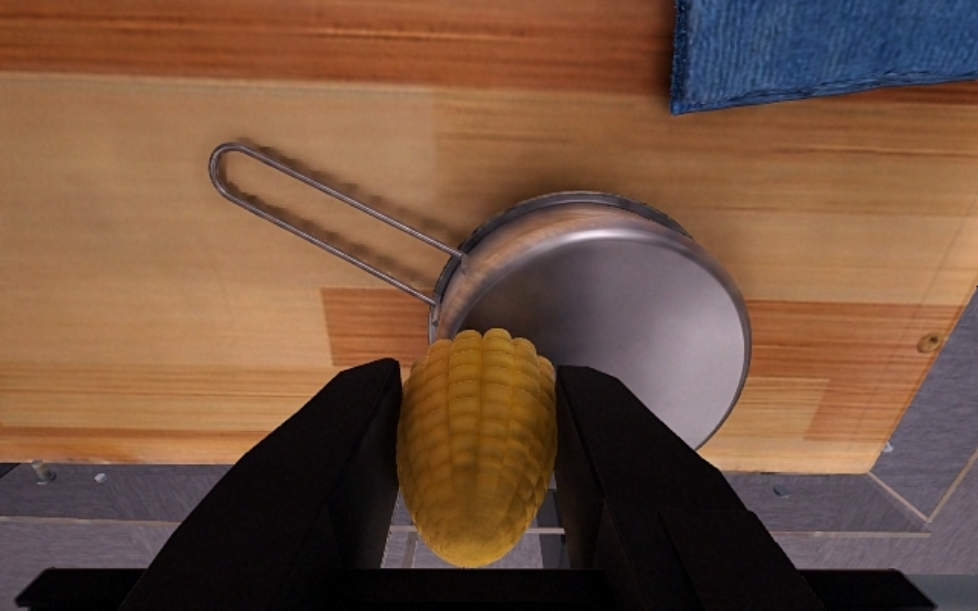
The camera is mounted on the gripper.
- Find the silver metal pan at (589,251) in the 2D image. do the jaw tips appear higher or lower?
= lower
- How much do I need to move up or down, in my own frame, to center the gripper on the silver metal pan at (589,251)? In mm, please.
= up 28
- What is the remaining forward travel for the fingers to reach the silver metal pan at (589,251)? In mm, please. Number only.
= 23
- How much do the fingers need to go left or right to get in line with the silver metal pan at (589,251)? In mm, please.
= right 26
